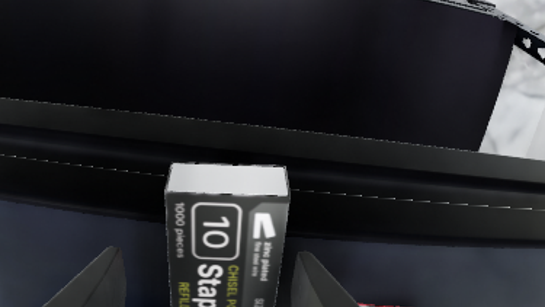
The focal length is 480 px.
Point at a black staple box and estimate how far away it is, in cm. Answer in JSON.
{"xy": [212, 255], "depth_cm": 11.0}
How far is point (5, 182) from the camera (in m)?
0.126
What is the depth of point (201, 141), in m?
0.159
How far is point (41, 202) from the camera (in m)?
0.122
